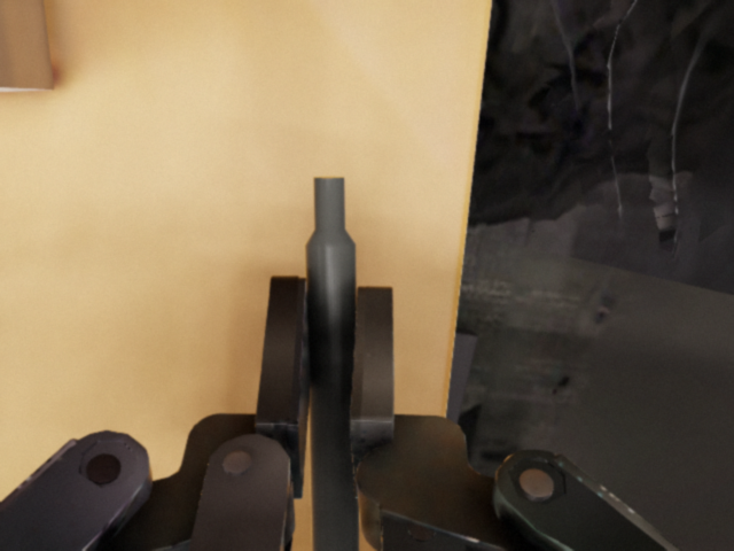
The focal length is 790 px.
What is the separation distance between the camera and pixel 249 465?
11.5cm

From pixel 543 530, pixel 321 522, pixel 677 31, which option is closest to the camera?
pixel 543 530

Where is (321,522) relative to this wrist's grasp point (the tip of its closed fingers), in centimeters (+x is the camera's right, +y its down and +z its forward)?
(-0.3, 4.4, 0.4)

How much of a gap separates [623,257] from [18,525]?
115.3 cm

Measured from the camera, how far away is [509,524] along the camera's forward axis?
109mm

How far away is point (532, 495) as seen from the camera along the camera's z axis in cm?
10.8

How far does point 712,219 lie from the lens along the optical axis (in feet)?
3.821

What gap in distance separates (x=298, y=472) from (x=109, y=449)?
32 millimetres

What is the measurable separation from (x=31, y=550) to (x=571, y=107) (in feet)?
3.492

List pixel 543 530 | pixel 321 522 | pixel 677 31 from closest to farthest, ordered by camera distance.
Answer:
1. pixel 543 530
2. pixel 321 522
3. pixel 677 31

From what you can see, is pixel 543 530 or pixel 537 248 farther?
pixel 537 248

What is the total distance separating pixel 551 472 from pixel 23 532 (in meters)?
0.072

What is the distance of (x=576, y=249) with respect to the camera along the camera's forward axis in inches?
45.51

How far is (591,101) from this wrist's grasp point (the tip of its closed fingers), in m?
1.028

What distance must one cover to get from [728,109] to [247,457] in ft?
3.929

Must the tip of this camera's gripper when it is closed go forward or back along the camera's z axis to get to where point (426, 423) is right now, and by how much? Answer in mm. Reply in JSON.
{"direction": "back", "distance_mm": 27}

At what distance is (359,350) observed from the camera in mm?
135

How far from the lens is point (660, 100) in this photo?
111.7 centimetres

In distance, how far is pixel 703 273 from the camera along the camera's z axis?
1.198 metres

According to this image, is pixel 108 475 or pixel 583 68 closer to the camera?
pixel 108 475

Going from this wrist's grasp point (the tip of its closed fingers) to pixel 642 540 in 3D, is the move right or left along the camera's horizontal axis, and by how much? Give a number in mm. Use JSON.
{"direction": "right", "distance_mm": 43}

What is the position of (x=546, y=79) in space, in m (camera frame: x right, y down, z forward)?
(0.249, -0.272, 1.094)

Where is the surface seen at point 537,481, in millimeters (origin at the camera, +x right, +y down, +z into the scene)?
(24, 29, 109)

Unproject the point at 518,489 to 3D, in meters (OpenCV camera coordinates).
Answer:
(0.021, 0.030, 0.110)

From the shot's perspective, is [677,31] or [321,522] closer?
[321,522]

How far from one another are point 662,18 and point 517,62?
0.219 m

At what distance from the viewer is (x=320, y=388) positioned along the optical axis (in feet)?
0.506
